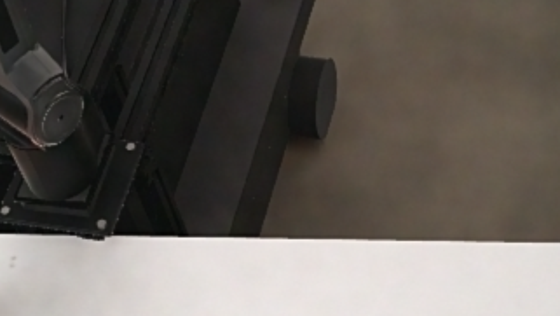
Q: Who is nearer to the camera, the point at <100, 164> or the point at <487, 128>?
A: point at <100, 164>
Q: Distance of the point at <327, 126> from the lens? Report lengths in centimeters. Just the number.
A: 227
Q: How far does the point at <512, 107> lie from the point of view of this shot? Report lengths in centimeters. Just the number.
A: 224
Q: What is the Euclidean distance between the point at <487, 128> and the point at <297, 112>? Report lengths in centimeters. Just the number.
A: 33
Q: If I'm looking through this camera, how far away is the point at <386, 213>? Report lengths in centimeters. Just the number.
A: 216
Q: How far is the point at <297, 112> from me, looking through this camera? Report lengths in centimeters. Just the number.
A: 219
